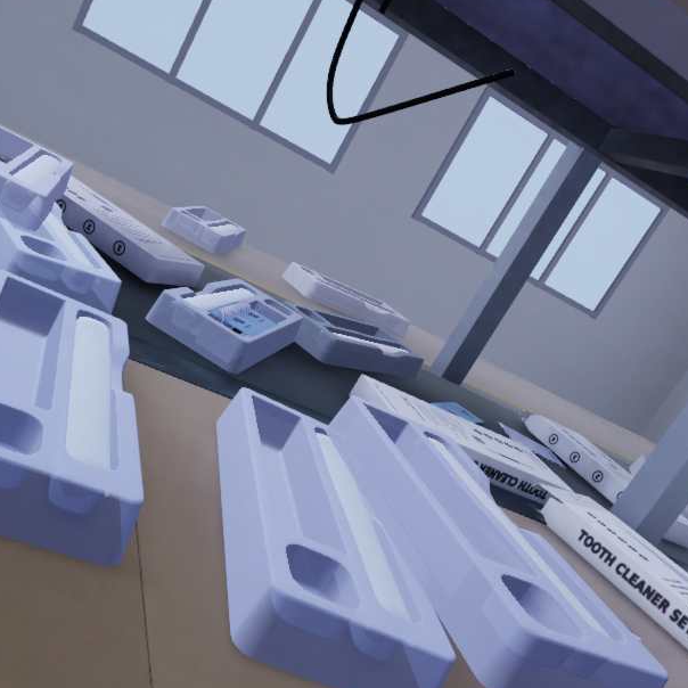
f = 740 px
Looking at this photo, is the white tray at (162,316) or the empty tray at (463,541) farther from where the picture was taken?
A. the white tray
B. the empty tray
A
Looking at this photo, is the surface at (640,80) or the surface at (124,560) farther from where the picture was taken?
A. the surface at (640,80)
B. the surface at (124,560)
A
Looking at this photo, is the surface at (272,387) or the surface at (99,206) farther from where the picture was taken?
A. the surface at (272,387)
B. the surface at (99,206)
B
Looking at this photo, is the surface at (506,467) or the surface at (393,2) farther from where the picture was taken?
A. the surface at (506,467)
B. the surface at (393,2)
B
